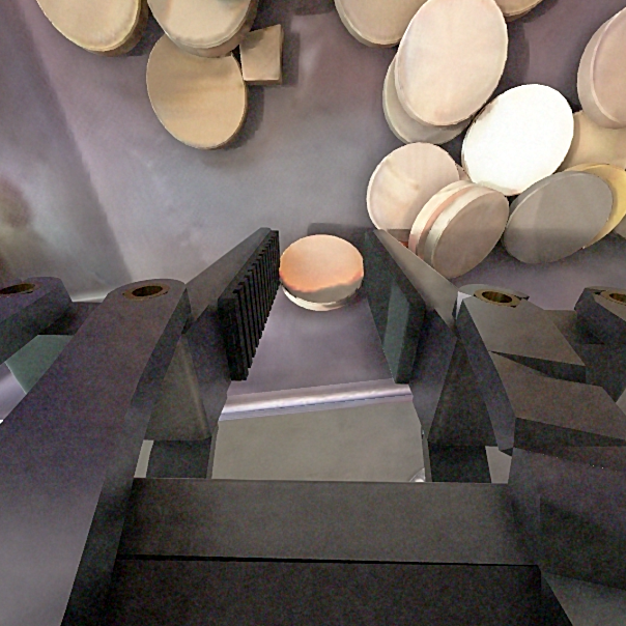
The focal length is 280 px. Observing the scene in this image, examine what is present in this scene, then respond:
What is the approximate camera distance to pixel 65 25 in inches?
3.73

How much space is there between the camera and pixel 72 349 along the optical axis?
29 mm

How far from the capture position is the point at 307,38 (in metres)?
0.098

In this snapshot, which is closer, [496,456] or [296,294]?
[296,294]

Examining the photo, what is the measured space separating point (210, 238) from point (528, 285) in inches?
5.12

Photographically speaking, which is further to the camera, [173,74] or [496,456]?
[496,456]

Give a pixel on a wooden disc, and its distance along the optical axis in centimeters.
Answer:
[328, 264], 11.2 centimeters

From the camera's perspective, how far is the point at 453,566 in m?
0.017

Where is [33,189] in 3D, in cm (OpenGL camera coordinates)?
(-11.5, 5.1, -12.0)

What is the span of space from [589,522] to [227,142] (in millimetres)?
128

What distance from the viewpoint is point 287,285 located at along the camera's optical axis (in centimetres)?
10.7

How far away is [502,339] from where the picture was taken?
0.101ft

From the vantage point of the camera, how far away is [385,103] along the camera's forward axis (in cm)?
10.0

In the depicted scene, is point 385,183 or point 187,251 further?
point 187,251

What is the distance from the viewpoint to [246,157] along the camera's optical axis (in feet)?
0.368

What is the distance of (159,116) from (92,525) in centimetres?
12.9

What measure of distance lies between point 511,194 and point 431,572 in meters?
0.128

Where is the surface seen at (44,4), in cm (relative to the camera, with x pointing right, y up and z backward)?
(-8.5, 9.8, -9.3)
